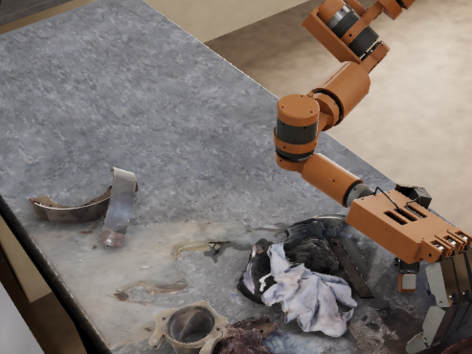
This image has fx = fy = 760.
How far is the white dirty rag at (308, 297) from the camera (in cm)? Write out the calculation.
Actual size ≈ 14.8 cm
Opposite edges: (270, 272), (346, 322)
Size in pixels = √((346 − 270)² + (322 − 272)²) = 91 px
Depth = focal length × actual size / size in pixels = 760 × 14.8 / 91 = 123.6 cm
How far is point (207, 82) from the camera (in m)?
1.774
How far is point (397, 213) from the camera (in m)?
1.122
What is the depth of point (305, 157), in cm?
122.2
